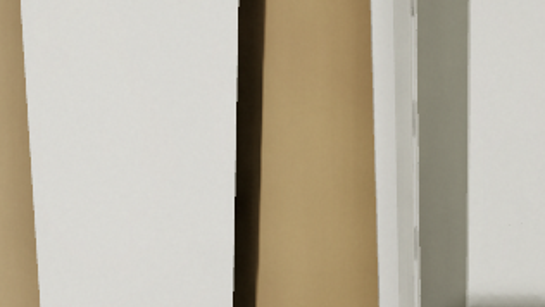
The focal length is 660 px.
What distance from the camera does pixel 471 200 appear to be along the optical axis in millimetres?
102

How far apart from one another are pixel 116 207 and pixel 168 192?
0.036 ft

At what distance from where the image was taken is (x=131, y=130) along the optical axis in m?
0.127

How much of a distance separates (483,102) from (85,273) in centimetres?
7.9

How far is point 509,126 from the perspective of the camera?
0.332ft

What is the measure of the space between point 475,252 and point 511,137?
1.7 cm

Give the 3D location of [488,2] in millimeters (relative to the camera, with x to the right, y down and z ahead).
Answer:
(28, -20, 98)

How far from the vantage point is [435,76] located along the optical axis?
110mm

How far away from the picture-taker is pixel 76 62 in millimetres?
122

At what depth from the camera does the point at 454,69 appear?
10.4 centimetres

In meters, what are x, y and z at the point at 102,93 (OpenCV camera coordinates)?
(-0.033, -0.011, 0.124)

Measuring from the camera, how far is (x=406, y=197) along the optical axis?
135 millimetres

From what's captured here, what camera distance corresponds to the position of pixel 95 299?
0.427 feet

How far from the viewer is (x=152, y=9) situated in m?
0.124

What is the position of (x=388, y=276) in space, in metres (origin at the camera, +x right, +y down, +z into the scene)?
(0.023, 0.026, 0.142)
